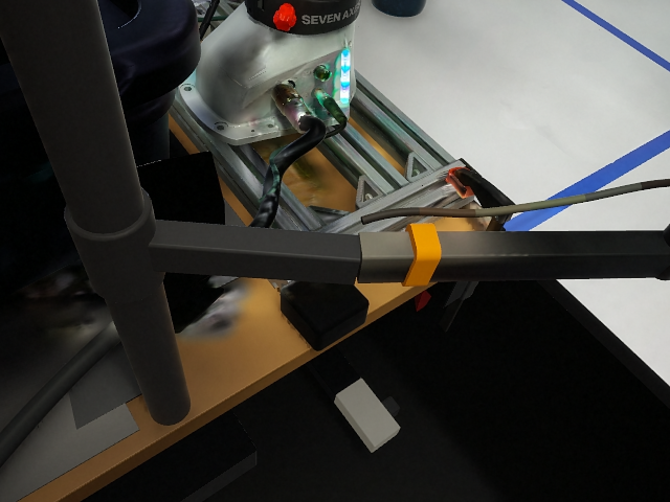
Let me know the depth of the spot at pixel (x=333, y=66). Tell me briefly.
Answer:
It's 64.5 centimetres away.
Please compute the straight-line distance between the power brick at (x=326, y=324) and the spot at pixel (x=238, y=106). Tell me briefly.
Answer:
Looks like 27.4 centimetres.
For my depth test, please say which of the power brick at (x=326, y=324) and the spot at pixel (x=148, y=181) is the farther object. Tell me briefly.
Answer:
The power brick at (x=326, y=324) is the farther one.
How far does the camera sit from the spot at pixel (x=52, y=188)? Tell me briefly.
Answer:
It's 47.4 centimetres away.
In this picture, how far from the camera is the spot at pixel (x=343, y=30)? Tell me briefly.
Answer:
62.9 centimetres from the camera.
